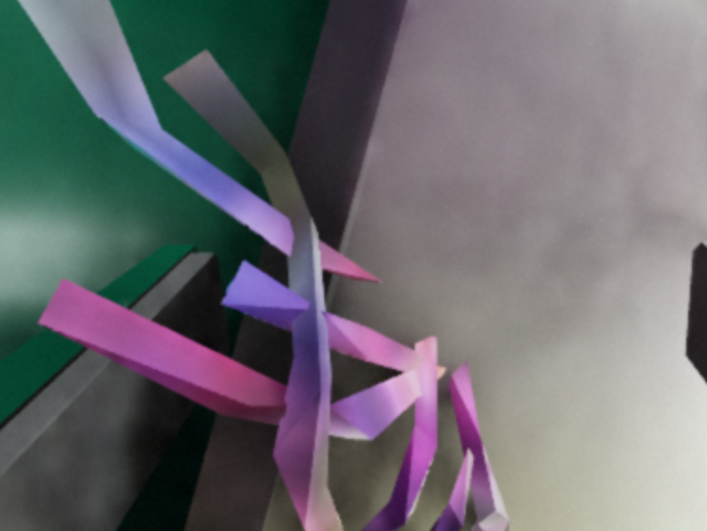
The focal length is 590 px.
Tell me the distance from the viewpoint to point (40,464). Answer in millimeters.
46mm.
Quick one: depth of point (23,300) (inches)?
3.5in.
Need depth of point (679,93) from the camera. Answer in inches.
3.0in.
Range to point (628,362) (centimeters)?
8.7cm.
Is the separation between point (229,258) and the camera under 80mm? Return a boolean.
False
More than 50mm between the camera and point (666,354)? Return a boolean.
True
